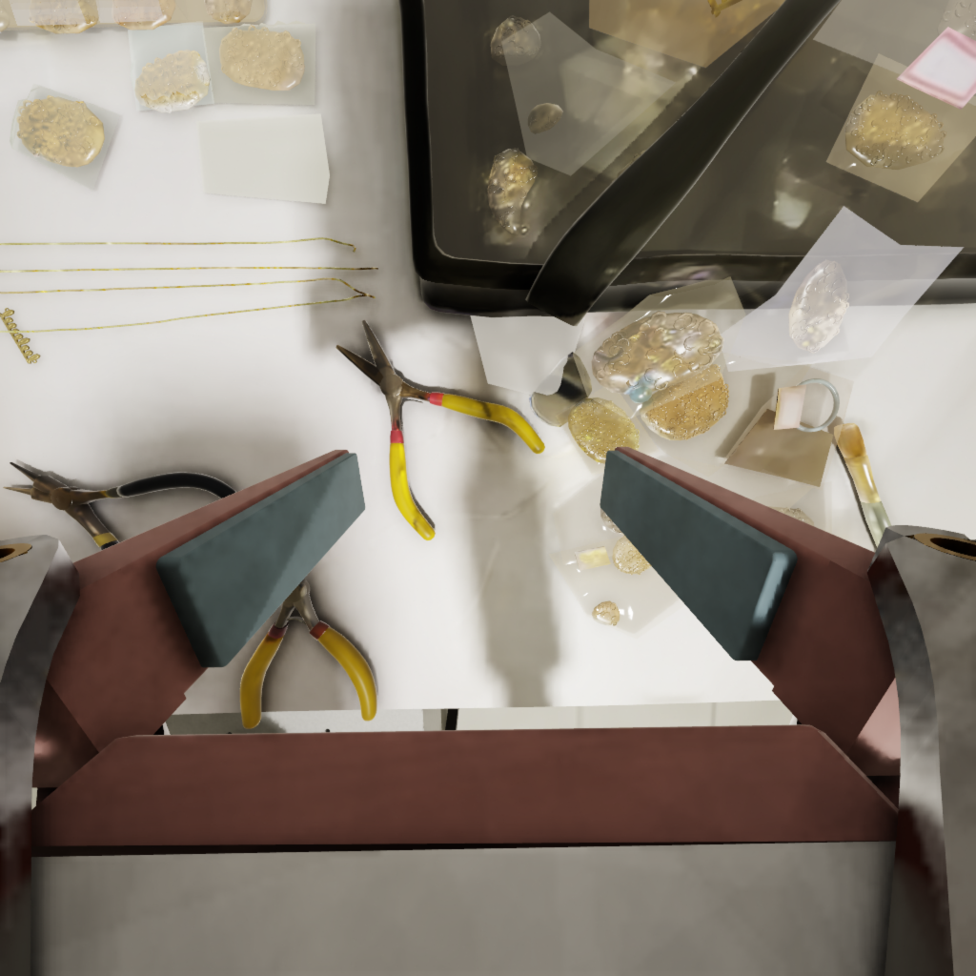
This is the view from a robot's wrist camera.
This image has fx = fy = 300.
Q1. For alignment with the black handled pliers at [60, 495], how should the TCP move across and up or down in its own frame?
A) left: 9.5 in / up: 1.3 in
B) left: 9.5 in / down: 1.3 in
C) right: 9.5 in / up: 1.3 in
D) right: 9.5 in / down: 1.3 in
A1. B

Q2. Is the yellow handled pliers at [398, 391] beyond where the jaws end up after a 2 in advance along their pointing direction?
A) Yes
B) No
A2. A

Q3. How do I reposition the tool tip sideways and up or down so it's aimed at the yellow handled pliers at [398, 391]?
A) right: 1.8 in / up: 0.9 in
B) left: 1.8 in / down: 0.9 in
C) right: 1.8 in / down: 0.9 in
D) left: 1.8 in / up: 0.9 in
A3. D

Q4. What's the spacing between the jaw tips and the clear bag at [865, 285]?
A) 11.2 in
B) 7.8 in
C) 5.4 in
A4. B

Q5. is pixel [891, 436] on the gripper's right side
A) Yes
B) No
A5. A

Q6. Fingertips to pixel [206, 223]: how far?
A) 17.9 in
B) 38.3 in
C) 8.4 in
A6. C

